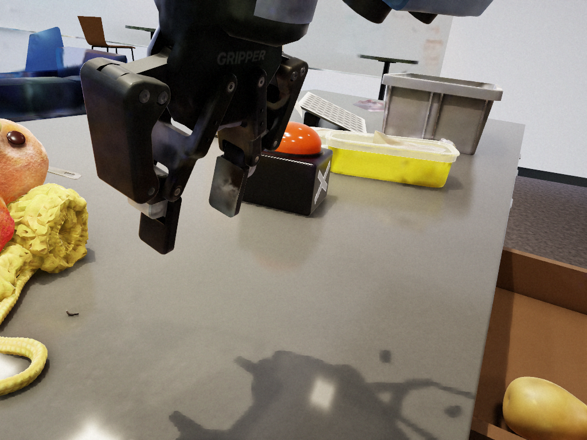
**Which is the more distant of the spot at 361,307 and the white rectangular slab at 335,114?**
white rectangular slab at 335,114

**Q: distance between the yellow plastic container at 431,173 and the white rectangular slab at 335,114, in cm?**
50.9

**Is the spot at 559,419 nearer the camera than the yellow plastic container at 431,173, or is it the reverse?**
spot at 559,419

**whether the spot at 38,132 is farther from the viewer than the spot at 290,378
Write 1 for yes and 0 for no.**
1

